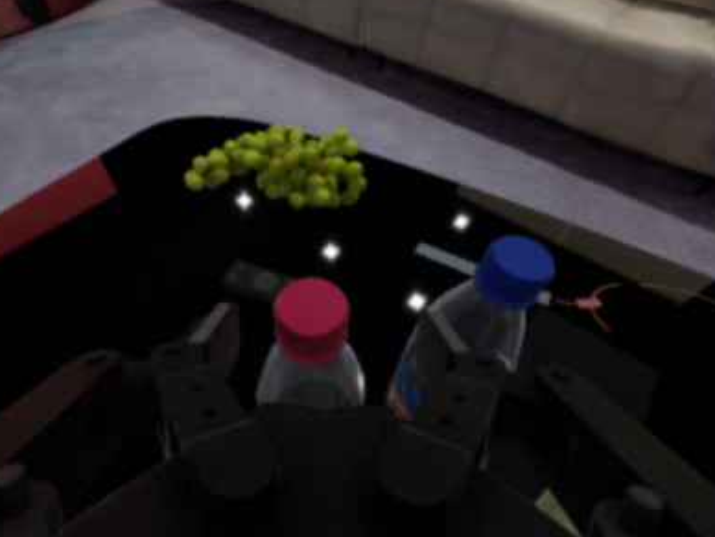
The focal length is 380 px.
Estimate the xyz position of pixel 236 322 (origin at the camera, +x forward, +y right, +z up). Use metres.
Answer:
(0.143, -0.048, -0.021)

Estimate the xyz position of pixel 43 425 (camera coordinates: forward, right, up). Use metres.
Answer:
(0.070, -0.063, -0.031)

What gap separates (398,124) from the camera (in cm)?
138.9

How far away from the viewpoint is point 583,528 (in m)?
0.085

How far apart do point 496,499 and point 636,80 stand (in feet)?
4.763

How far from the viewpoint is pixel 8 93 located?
4.297ft

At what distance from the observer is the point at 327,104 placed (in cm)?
143.9

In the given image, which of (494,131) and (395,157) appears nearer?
(395,157)

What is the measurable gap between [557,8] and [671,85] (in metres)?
0.393

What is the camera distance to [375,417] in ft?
0.271

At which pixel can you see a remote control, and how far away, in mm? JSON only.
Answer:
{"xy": [251, 283], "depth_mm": 421}

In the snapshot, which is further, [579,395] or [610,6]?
[610,6]

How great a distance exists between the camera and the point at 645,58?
111.7 cm

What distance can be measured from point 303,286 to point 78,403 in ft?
0.282

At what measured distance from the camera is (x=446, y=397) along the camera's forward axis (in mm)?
82

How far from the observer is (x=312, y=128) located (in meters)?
1.329

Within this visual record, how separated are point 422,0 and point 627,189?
92.2cm

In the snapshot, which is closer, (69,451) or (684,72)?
(69,451)
